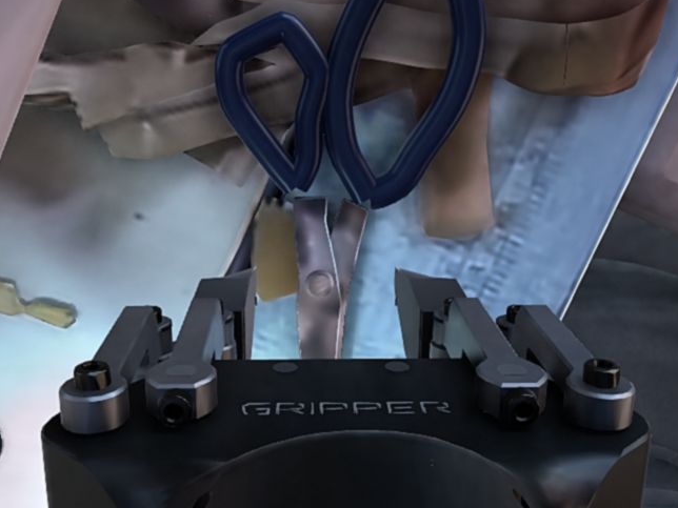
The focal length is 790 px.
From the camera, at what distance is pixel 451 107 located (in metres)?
0.253

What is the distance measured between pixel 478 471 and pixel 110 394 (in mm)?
55

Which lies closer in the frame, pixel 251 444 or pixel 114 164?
pixel 251 444

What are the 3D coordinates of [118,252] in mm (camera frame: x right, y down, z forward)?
(-80, 0, 283)

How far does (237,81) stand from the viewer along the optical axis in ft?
0.809

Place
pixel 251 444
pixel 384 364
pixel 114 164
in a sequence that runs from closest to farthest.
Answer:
pixel 251 444 < pixel 384 364 < pixel 114 164

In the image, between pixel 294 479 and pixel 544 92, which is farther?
pixel 544 92

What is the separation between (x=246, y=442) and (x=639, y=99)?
0.220m

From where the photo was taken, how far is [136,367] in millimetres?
136

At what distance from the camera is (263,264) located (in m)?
0.282

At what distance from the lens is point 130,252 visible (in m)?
0.283

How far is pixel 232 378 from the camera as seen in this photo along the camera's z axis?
136 mm

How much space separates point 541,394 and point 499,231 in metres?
0.170

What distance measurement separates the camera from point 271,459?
3.60 inches

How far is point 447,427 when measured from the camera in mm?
120

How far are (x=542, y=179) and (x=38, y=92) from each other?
0.569 ft

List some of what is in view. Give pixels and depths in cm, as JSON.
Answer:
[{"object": "crumpled fabric band", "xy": [152, 79], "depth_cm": 25.1}, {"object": "blue-handled scissors", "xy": [337, 261], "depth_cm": 27.2}]

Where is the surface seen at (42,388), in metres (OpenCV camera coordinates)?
(-0.110, 0.050, 0.292)
